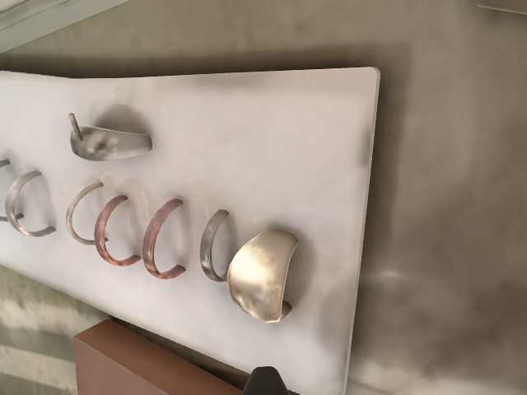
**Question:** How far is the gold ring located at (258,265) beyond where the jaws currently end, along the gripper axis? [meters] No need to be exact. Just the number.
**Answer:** 0.01

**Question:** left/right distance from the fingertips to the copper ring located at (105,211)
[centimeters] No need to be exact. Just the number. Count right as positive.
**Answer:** -4

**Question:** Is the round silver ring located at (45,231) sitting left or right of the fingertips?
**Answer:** left

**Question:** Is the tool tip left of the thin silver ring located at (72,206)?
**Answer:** no

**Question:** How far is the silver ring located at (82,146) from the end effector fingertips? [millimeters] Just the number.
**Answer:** 70

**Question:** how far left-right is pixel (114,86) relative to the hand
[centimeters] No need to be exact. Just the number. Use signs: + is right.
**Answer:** -4

